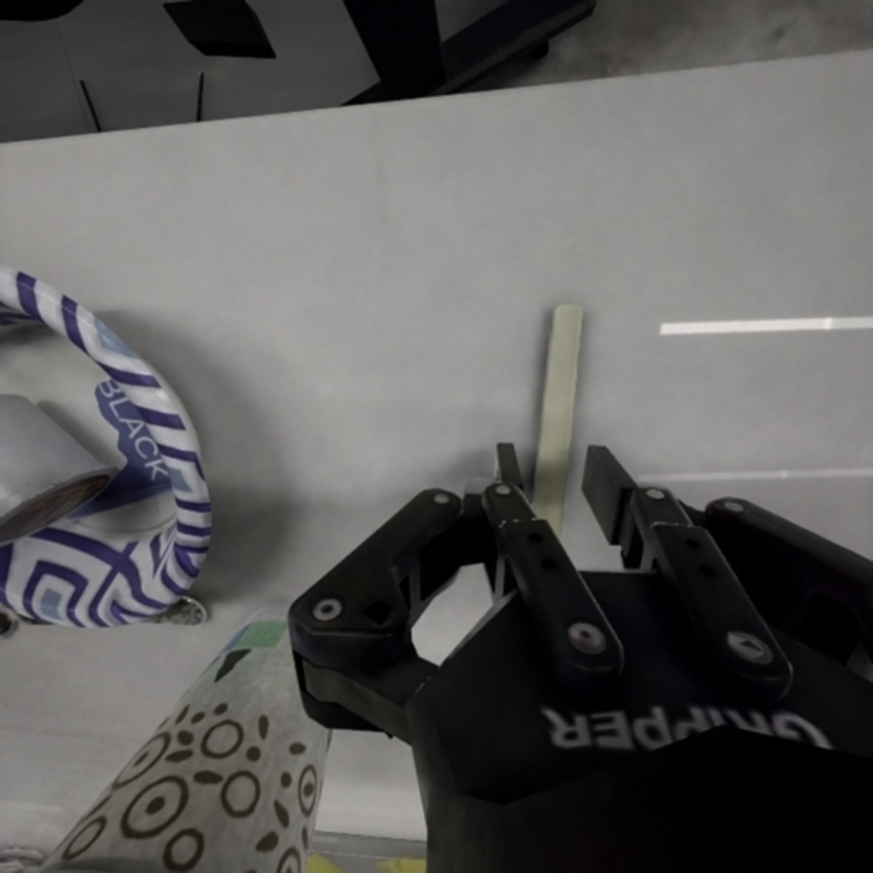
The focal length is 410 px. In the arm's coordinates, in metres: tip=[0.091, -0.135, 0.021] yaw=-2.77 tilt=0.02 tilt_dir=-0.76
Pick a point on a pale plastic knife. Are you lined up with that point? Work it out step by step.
Pale plastic knife: at (564, 328)
Going straight down, the gripper lands at: (545, 460)
Gap right in the picture ~ 0.002 m
Gap up in the picture ~ 0.054 m
Picture right, in the arm's axes = (cos(yaw), sin(yaw)) = (cos(-2.77), sin(-2.77)) = (-0.932, -0.363)
Picture up, in the arm's axes = (-sin(yaw), cos(yaw)) = (0.363, -0.932)
Move = gap right * picture right + gap up * picture up = 0.002 * (-0.932, -0.363) + 0.054 * (0.363, -0.932) = (0.018, -0.051) m
Target = tip + move = (0.091, -0.135) + (0.018, -0.051) = (0.109, -0.186) m
Distance to move = sqrt(0.018**2 + (-0.051)**2) = 0.054 m
Lined up (within 0.02 m)? 0.054 >= 0.02, so no
